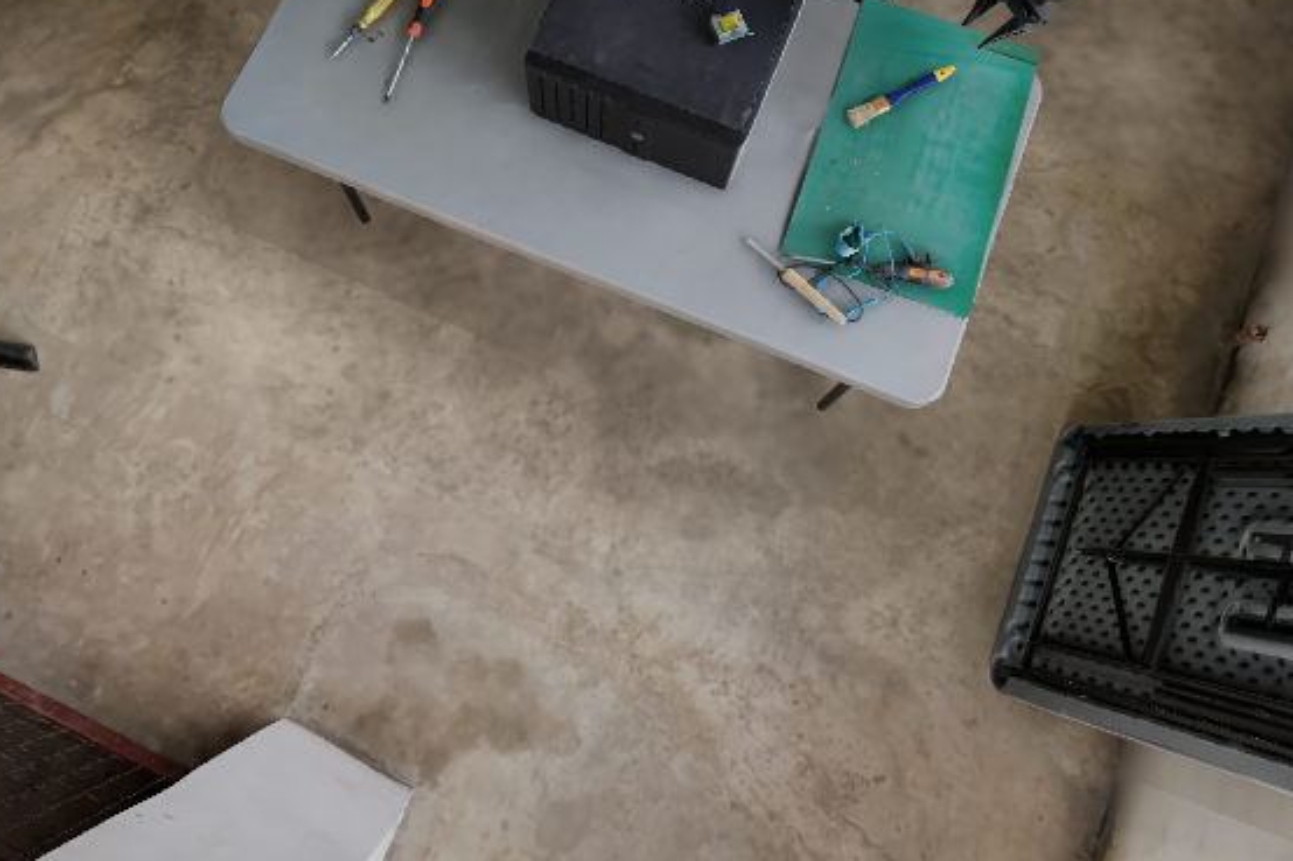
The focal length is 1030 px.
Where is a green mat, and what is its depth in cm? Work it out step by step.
Position in the image: (965, 129)
Endpoints: (821, 126), (1005, 186)
Size in the image = sqrt((1005 - 821)^2 + (186 - 126)^2) = 194 px
Real size ≈ 30.6 cm
Distance = focal length * real size / size in the image = 1030 * 30.6 / 194 = 162.5 cm
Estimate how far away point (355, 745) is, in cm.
209.6
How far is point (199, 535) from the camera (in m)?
2.192
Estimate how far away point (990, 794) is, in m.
2.101
